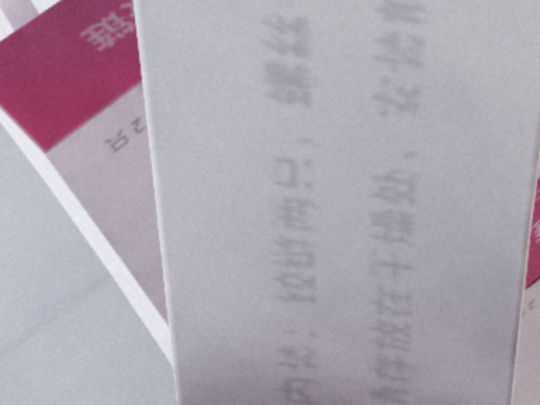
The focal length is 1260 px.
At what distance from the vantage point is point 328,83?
8.3 cm

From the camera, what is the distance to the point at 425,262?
0.092m

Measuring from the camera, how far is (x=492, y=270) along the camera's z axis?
0.091 m

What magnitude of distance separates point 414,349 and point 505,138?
22 millimetres

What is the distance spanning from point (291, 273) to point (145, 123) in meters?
0.106

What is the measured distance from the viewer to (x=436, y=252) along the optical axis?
0.091 metres

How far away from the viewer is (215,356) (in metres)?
0.102

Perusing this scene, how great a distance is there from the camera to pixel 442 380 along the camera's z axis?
100 millimetres

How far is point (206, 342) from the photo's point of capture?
0.101 metres

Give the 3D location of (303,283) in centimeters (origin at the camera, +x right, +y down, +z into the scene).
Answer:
(0.3, 0.6, 9.5)

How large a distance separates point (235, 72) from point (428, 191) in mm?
16

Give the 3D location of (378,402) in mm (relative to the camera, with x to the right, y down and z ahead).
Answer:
(9, 16, 103)

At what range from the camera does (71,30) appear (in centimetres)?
20.5

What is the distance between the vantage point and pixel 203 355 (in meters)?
0.102

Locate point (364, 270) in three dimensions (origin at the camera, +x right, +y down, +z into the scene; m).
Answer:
(0.007, 0.005, 0.094)
